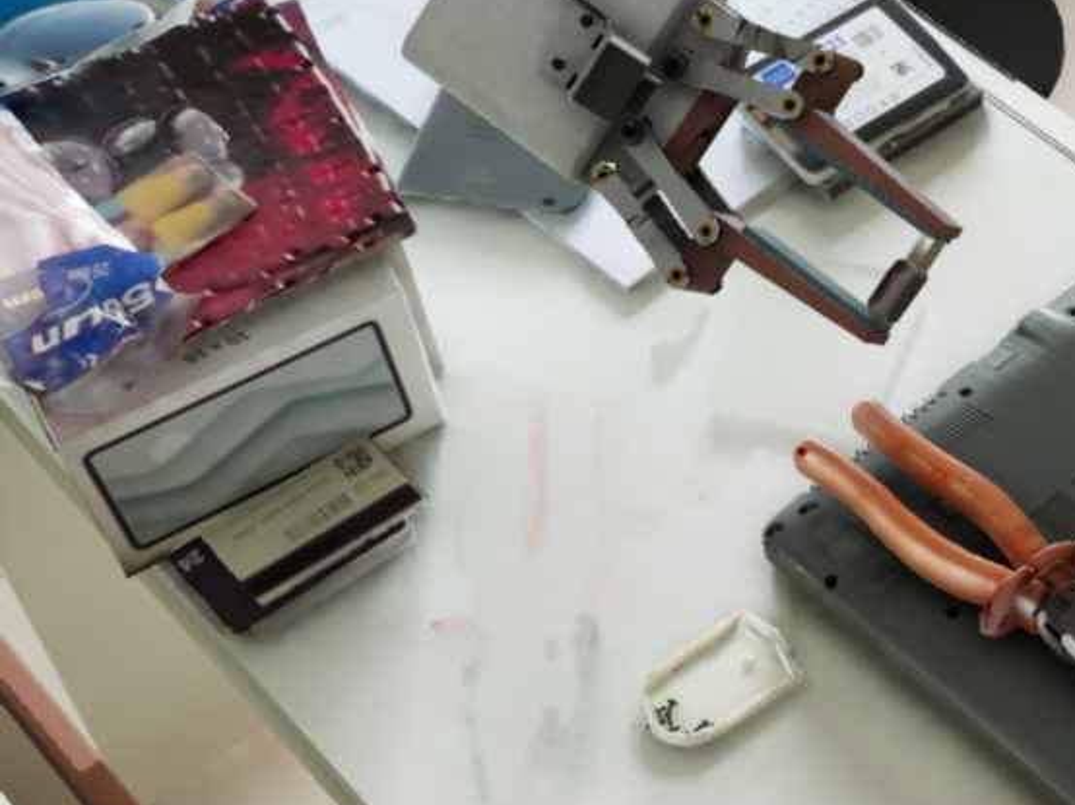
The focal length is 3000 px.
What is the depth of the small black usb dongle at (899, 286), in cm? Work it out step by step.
Actual span ≈ 3.4 cm
Opposite edges: (875, 321), (933, 238)
Span in the image = √((933 − 875)² + (321 − 238)²) = 101 px
Distance from the camera = focal length × actual span ÷ span in the image = 3000 × 3.4 ÷ 101 = 101.0 cm
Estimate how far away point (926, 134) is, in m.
1.45
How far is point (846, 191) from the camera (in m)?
1.43
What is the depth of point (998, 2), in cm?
260.1
